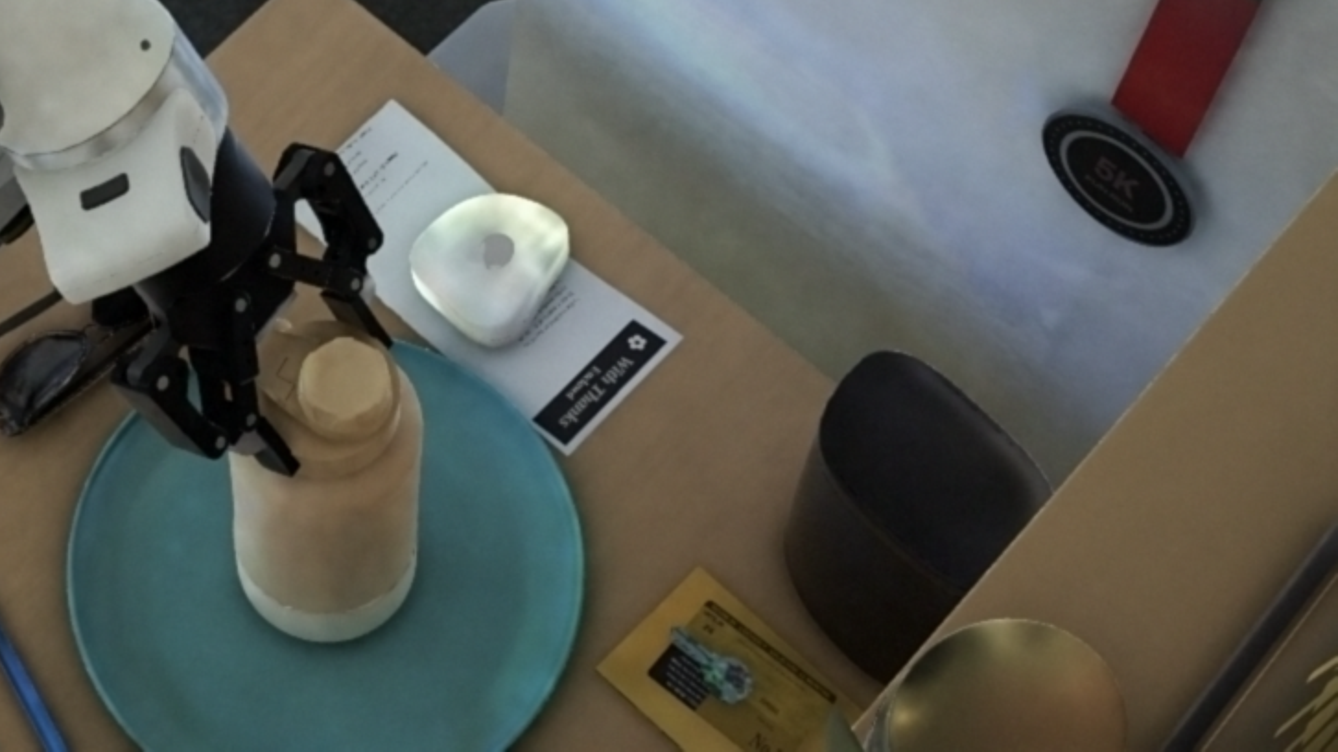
Am I right that the white rounded case is wider than 0.1 feet? Return JSON. Answer: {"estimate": true}
